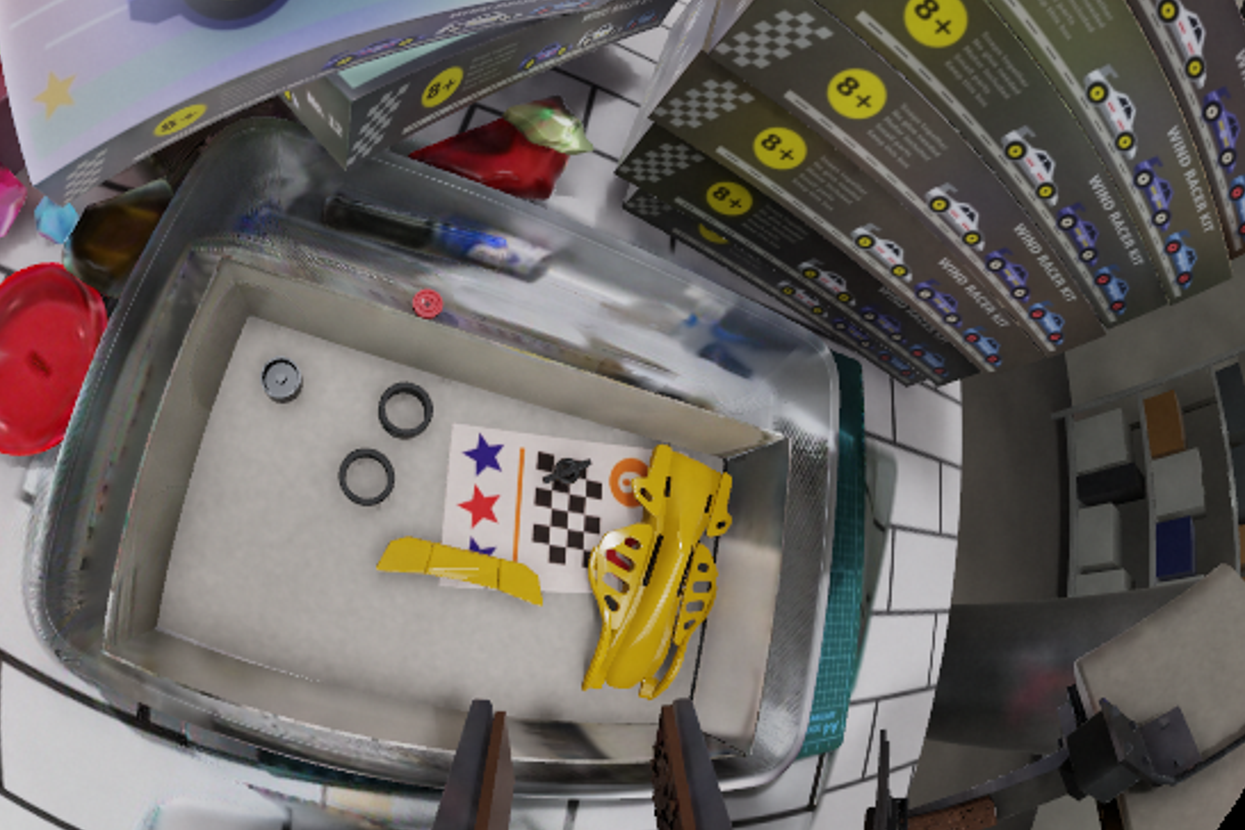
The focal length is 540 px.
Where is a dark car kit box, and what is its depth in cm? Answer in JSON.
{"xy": [785, 158], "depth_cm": 19.2}
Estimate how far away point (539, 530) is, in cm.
20.8
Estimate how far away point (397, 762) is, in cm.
13.9
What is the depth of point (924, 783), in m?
1.135
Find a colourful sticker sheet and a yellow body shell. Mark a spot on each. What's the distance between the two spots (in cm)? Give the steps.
Colourful sticker sheet: at (555, 541), depth ≈ 20.9 cm
Yellow body shell: at (689, 493), depth ≈ 22.5 cm
Offset across the image ≈ 5.9 cm
Depth offset = 22.5 - 20.9 = 1.6 cm
Distance = √(offset across the image² + depth offset²) = √(5.9² + 1.6²) = 6.1 cm
